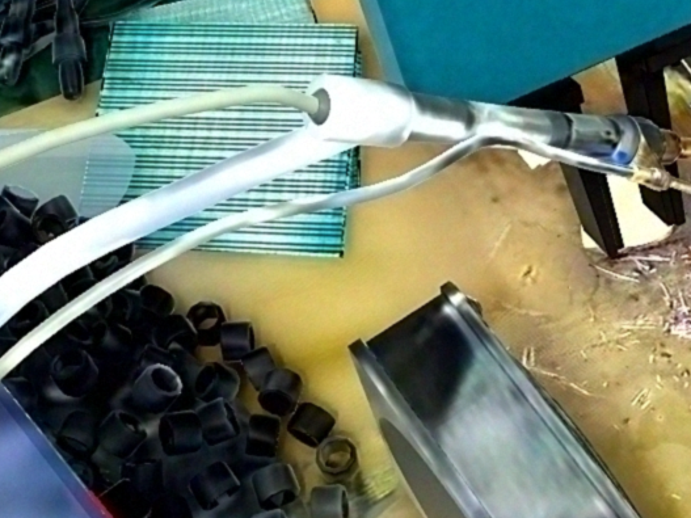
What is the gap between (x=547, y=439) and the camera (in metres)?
0.392

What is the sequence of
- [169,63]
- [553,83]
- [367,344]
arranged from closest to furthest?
[367,344] → [553,83] → [169,63]

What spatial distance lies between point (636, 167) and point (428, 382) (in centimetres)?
9.7

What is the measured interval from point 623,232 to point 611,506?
0.620ft

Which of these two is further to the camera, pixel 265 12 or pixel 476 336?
pixel 265 12

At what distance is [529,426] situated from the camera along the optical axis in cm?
39.5

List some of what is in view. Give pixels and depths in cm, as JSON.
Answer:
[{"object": "tube", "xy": [60, 316], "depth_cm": 36.4}, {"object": "soldering iron", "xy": [371, 113], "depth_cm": 38.5}, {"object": "black ring nut", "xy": [320, 424], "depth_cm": 51.7}, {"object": "black rectangular box", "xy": [530, 487], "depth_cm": 38.6}]

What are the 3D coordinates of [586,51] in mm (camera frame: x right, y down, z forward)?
(81, -70, 476)

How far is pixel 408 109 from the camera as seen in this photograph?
1.287 feet

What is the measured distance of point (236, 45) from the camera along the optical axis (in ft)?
2.048

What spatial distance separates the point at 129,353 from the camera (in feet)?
1.773

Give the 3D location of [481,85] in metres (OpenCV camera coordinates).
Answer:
(0.045, -0.058, 0.471)

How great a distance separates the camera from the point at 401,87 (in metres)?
0.396

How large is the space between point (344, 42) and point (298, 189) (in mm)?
75

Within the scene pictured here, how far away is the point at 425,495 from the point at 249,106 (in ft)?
0.653

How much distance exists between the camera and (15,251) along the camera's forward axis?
1.825ft

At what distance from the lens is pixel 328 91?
0.383 m

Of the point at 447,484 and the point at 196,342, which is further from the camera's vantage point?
the point at 196,342
